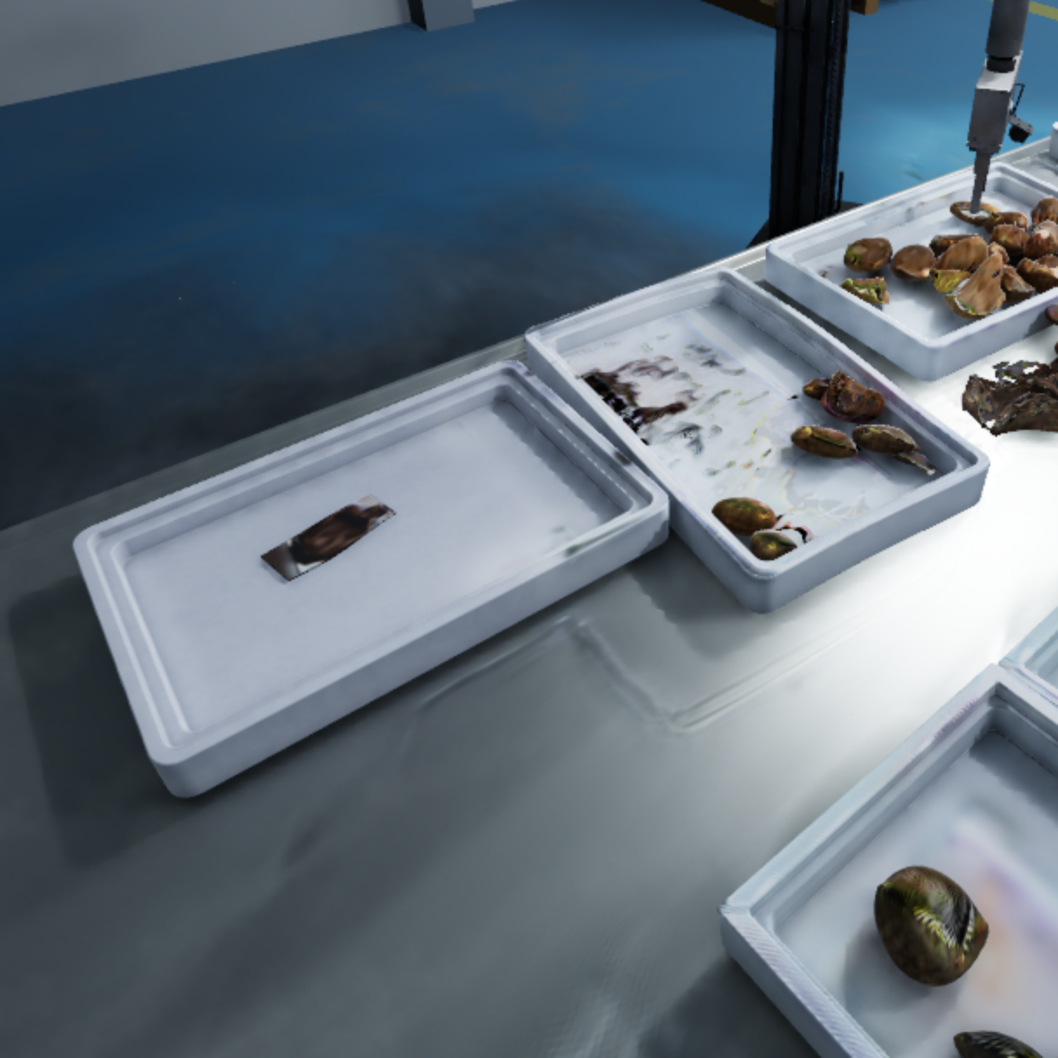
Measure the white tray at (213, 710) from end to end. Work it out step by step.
Physical size ≈ 47.0 cm
Endpoints: (118, 674), (586, 423)
Size in the image = √((586 - 118)² + (674 - 423)²) = 531 px
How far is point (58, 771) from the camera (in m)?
0.790
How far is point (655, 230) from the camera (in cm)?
313.7
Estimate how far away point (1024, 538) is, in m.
0.966
